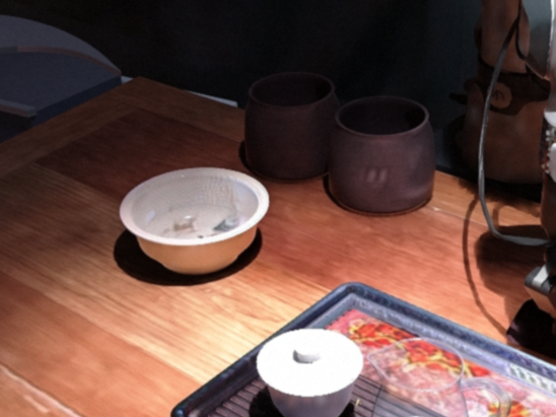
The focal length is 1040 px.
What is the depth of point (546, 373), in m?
0.914
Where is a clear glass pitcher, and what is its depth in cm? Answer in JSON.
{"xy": [430, 412], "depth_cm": 80.0}
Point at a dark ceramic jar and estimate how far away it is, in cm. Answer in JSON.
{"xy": [285, 111], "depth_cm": 129.6}
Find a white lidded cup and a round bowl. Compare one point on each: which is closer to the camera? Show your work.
White lidded cup: pixel (303, 410), depth ≈ 85.2 cm
Round bowl: pixel (174, 214), depth ≈ 125.3 cm
Comparison: 85.2 < 125.3
Closer to the camera: white lidded cup
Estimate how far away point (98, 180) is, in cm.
138.9
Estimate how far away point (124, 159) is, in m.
1.434
